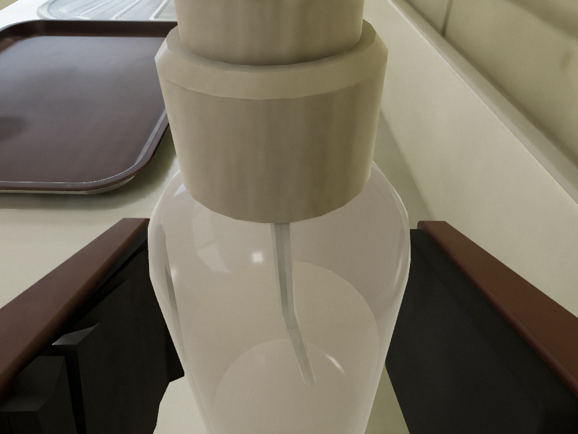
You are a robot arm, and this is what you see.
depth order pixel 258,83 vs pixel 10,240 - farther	Pixel 10,240.
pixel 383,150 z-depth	375 millimetres.
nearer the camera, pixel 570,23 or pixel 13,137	Pixel 570,23.
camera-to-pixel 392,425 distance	191 millimetres.
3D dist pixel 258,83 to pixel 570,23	215 millimetres.
